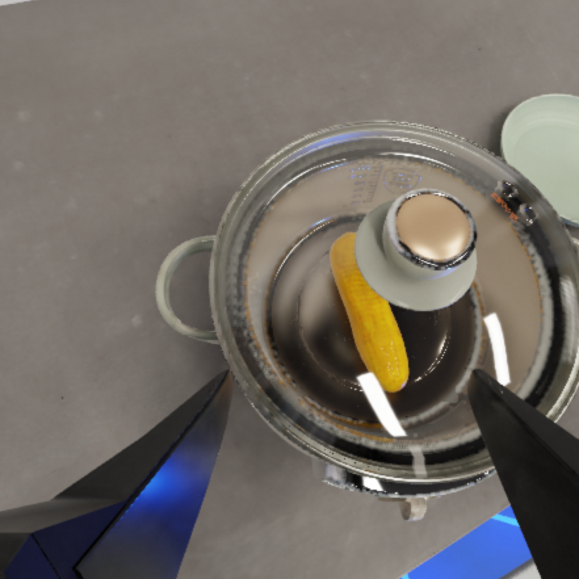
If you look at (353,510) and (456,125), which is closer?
(353,510)

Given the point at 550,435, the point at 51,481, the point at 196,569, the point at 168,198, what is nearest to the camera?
the point at 550,435

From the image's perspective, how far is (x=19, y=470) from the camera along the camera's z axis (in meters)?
0.314

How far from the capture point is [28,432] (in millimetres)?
324

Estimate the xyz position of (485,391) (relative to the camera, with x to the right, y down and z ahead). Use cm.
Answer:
(6.5, 3.3, 11.0)

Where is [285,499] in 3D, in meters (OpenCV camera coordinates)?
(0.000, 0.171, 0.297)

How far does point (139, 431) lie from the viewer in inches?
12.61

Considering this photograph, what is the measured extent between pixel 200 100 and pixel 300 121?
0.407 feet

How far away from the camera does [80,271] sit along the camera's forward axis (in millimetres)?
374

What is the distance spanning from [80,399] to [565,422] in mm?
435

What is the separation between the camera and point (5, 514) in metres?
0.071

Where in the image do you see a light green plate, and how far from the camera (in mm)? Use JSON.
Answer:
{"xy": [569, 156], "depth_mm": 407}

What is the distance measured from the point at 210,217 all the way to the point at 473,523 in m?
0.375

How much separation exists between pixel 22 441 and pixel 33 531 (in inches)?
12.86

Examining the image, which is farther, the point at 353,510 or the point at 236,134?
the point at 236,134

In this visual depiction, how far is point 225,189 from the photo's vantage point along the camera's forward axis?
40.3 cm

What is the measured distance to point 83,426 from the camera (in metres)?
0.324

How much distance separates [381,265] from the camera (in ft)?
0.609
